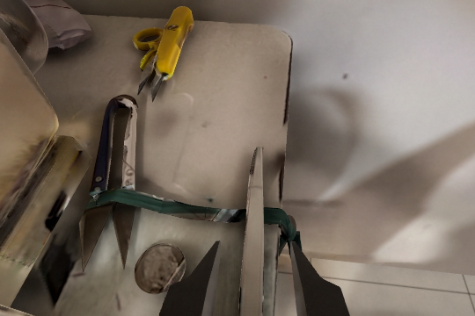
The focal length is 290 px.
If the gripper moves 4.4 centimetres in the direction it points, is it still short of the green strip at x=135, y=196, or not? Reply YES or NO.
NO
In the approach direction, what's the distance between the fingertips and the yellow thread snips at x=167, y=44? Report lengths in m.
0.134 metres
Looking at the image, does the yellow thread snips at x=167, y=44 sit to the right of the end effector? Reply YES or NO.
NO
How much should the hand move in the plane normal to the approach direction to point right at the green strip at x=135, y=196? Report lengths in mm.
60 millimetres to the left, 12 millimetres up
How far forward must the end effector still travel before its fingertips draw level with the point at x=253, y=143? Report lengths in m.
0.064 metres
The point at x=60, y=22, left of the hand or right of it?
Left
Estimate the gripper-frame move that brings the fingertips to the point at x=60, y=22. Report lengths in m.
0.166 metres to the left, 0.102 metres up, 0.163 metres forward
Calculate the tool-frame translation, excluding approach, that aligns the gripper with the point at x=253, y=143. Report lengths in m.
0.001 metres to the left, 0.027 metres up
